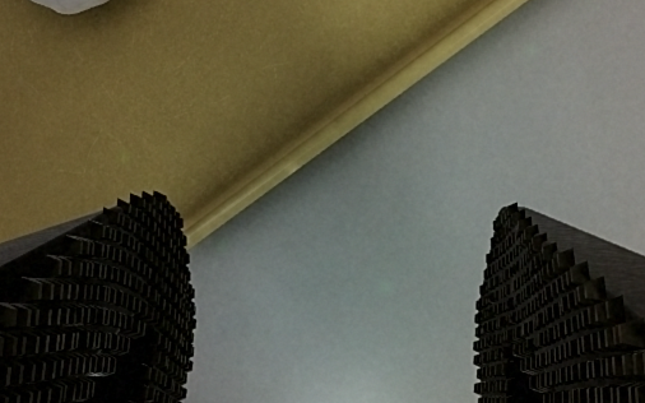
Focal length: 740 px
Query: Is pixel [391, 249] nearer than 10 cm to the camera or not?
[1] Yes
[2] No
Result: [2] No
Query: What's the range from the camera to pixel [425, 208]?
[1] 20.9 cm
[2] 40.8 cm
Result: [1] 20.9 cm
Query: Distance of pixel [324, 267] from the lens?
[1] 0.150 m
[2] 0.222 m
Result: [2] 0.222 m
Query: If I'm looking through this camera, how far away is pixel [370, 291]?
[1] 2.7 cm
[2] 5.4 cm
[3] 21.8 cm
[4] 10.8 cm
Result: [3] 21.8 cm
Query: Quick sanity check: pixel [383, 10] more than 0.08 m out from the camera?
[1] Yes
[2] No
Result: [1] Yes
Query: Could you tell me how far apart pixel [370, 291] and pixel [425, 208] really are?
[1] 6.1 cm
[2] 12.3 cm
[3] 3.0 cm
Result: [3] 3.0 cm
